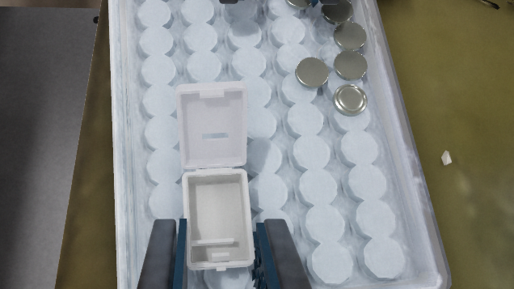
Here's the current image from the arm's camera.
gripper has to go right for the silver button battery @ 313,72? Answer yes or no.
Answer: yes
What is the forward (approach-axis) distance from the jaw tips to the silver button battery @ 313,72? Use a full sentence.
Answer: Looking down the gripper's axis, the fingertips are behind the silver button battery @ 313,72 by 4.3 cm.
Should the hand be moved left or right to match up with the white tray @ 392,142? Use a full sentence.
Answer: For alignment with the white tray @ 392,142, the direction of travel is right.
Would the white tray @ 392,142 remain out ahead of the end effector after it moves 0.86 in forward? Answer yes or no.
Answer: yes
